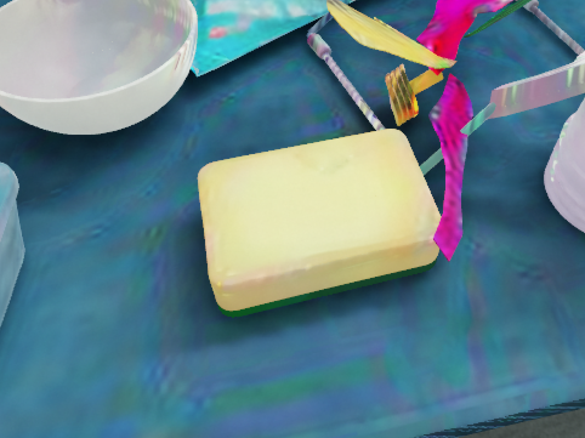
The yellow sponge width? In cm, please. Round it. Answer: 11 cm.
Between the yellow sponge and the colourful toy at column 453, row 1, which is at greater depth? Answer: The colourful toy.
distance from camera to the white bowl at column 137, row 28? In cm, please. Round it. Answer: 39 cm.
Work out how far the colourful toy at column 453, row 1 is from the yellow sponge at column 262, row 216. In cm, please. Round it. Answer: 20 cm.
